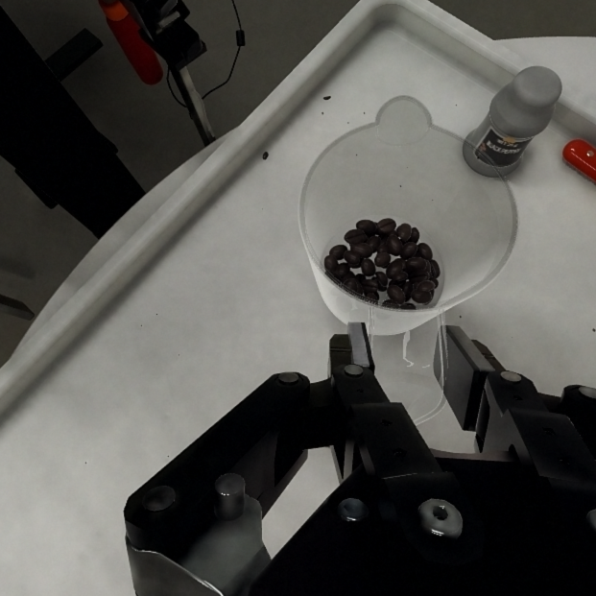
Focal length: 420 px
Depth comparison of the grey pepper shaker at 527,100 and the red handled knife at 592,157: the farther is the red handled knife.
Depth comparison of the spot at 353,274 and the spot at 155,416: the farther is the spot at 155,416.
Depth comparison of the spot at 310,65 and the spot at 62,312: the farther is the spot at 310,65.
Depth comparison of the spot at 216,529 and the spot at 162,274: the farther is the spot at 162,274.
